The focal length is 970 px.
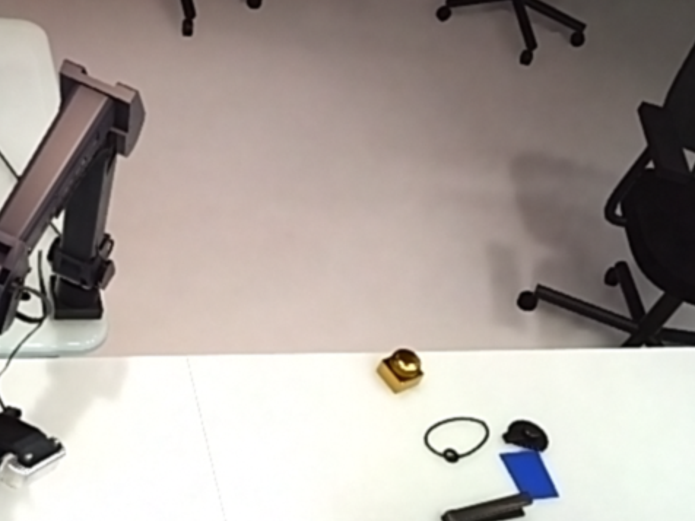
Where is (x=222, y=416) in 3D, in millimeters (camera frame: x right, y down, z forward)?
(-169, 213, 1303)

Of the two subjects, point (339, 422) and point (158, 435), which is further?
point (339, 422)

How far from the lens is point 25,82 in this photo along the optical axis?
167.0 centimetres

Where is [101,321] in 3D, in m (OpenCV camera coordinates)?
(-0.349, 0.087, 1.352)

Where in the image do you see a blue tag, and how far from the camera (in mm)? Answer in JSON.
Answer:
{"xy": [523, 463], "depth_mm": 1417}

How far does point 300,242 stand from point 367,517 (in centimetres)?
155.4

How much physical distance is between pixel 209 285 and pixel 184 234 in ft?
0.630

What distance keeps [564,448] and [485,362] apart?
177mm

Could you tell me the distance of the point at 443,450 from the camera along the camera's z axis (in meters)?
1.390

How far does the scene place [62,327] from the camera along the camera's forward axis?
51.83 inches

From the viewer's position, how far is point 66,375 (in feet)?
4.147

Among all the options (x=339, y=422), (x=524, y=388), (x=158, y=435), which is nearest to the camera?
(x=158, y=435)

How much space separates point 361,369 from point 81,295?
1.405ft

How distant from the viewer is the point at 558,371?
5.212 feet

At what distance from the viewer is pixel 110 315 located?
2341mm

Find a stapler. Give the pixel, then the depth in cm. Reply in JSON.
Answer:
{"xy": [501, 508], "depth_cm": 131.0}

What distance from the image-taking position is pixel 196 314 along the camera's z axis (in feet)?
8.001

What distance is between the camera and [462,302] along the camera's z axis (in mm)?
2803
